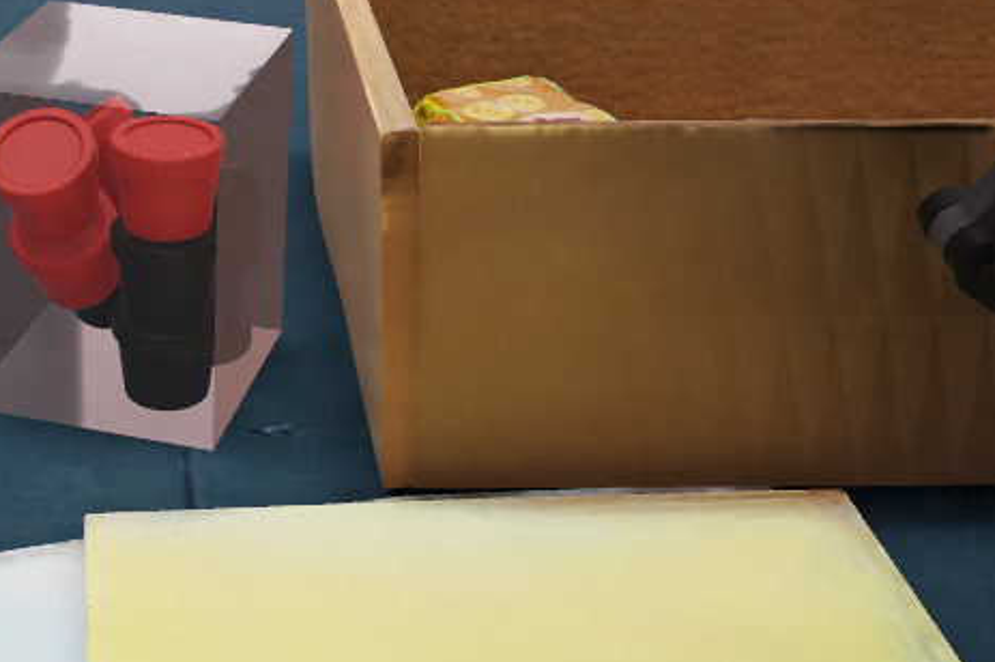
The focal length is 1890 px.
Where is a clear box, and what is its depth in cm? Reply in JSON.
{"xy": [172, 123], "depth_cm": 51.7}
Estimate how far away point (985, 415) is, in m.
0.54
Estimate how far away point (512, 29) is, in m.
0.74
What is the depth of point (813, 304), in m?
0.52
